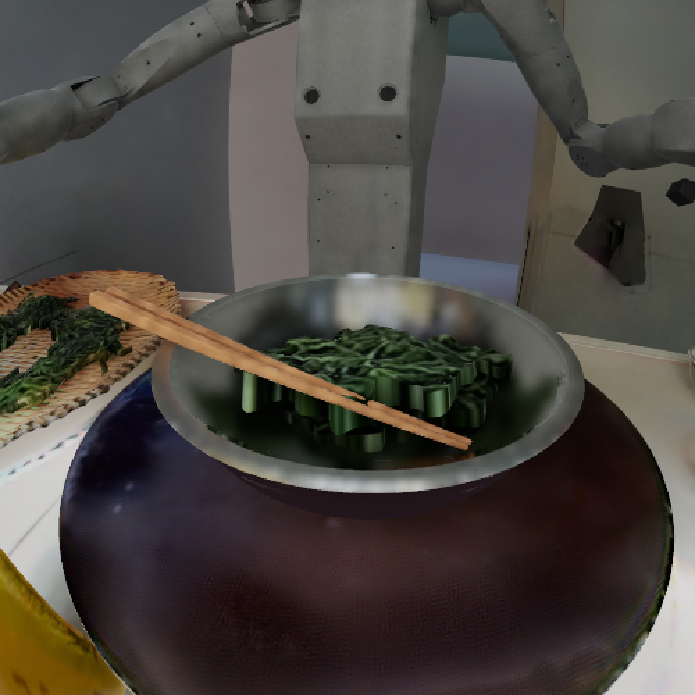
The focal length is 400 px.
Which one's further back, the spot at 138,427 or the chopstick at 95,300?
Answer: The spot at 138,427
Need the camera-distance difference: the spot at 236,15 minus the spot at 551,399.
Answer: 37 centimetres
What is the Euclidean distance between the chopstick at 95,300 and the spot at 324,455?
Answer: 15 centimetres
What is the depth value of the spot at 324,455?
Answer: 21 centimetres
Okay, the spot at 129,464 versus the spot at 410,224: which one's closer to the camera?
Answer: The spot at 129,464
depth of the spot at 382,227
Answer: 65 centimetres
